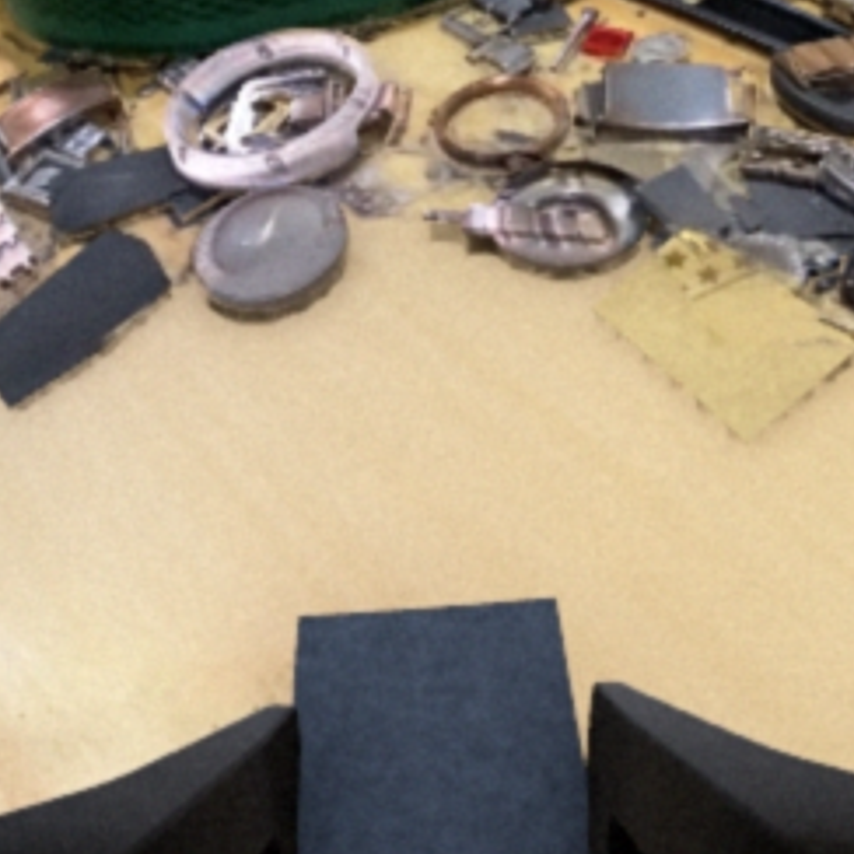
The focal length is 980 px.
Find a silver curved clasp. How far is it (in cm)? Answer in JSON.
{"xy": [677, 103], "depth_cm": 24.1}
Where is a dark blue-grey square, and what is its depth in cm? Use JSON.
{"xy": [477, 799], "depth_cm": 9.1}
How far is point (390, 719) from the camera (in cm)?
9.4
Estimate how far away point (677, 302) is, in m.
0.208
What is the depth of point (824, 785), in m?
0.049
